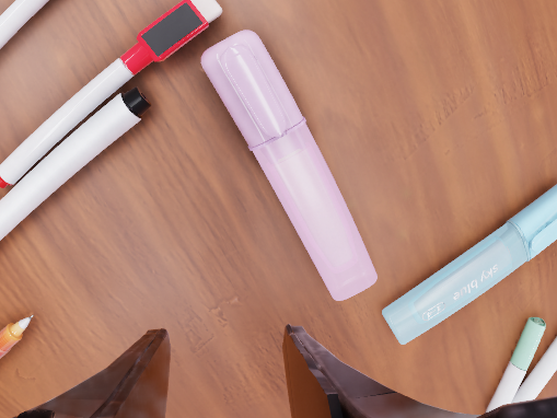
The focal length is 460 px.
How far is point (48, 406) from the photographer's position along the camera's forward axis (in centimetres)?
7.1

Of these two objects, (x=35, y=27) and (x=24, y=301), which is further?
(x=24, y=301)

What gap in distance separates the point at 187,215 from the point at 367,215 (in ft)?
0.256

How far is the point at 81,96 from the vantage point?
6.14 inches

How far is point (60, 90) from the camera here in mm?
163

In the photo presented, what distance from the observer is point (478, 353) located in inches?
9.43

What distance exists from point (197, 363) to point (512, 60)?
0.210 m

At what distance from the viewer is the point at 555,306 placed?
240 millimetres

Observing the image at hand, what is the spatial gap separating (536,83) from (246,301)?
17.5 cm

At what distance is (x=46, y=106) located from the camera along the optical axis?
164 mm

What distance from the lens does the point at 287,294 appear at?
20.7cm

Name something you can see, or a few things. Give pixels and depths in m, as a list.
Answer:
- light purple highlighter cap [247, 101]: 0.158 m
- blue highlighter cap [535, 224]: 0.200 m

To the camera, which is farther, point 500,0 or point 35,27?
point 500,0

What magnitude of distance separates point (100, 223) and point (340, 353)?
0.436 ft

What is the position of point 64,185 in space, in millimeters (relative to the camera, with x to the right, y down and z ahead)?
(-88, -11, 174)

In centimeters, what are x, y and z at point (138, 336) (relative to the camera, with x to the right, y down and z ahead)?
(-6.5, 5.9, 20.1)

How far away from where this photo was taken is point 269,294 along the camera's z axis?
205 mm
